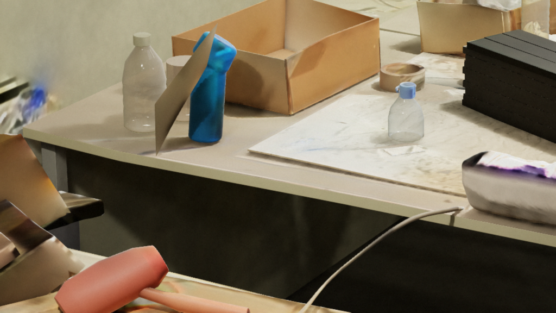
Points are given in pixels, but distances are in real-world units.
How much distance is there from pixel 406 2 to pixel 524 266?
919mm

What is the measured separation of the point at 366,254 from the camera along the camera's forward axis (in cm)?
611.6

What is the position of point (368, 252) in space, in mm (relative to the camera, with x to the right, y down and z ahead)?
(259, 274, 6131)

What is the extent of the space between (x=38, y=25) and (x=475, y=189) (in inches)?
44.37

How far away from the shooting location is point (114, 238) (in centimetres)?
506.0

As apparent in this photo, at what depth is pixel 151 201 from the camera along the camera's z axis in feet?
16.937

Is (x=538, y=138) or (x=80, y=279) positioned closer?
(x=80, y=279)

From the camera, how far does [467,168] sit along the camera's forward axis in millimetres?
4085

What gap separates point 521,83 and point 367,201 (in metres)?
0.519

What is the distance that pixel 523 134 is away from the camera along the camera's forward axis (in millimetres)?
4551

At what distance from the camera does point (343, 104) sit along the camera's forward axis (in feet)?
15.545

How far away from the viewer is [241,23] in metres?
5.012

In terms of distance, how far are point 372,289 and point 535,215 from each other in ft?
6.143

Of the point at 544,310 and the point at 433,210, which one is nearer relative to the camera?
the point at 433,210

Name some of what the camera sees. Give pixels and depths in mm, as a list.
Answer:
- whitish package (532, 197): 4013 mm
- red mallet (89, 291): 3716 mm
- clear bottle (139, 70): 4558 mm

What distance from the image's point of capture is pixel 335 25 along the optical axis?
5.041m

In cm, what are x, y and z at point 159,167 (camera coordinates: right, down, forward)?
(-24.8, 2.2, 447.5)

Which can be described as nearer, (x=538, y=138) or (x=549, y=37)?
(x=538, y=138)
